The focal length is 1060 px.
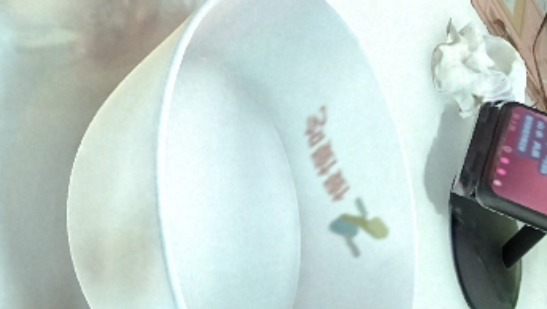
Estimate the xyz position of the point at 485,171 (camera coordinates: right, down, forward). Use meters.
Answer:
(0.110, 0.008, 0.560)

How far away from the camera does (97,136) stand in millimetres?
310

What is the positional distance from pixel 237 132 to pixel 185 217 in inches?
1.74

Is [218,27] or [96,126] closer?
[96,126]

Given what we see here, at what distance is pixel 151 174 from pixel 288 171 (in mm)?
127

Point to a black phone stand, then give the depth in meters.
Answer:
[482, 236], 0.611 meters

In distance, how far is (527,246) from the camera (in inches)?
24.14

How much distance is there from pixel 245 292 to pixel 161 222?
3.85 inches

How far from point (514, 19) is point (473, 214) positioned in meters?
0.18

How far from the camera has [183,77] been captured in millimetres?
347

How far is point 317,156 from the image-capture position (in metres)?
0.39

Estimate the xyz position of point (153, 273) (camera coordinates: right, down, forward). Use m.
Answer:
(-0.031, 0.030, 0.275)

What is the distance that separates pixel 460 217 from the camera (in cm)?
59.6

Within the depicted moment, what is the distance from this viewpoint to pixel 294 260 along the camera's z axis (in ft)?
1.27

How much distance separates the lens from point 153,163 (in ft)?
0.89

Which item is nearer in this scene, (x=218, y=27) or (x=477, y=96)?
(x=218, y=27)

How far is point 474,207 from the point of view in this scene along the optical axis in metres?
0.61

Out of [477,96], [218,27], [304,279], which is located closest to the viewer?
[218,27]
